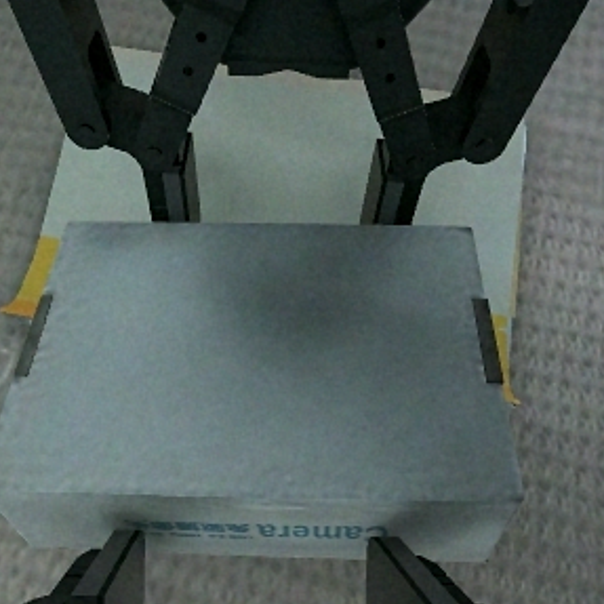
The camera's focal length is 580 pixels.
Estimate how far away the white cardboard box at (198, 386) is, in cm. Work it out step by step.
Real size ~ 12.8 cm
Opposite edges: (12, 381), (504, 395)
Apparent size = sqrt((504 - 12)**2 + (395 - 381)**2) = 492 px
Depth = focal length * real size / apparent size = 580 * 12.8 / 492 = 15.1 cm
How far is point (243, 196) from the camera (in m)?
0.257
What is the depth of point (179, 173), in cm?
17.5
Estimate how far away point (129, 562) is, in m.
0.132
